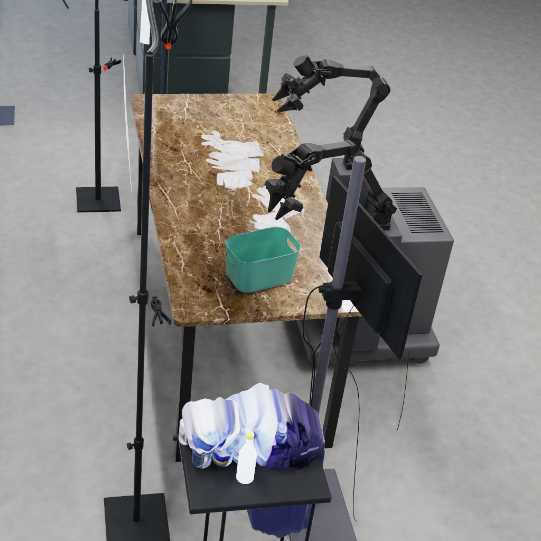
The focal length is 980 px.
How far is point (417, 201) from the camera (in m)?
4.187
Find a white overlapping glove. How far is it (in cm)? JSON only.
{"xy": [247, 151], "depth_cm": 417.0}
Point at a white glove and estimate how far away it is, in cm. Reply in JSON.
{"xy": [233, 161], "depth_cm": 410.2}
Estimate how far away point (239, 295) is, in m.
3.421
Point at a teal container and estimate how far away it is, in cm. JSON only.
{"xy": [259, 255], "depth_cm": 355.8}
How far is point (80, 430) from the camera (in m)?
3.835
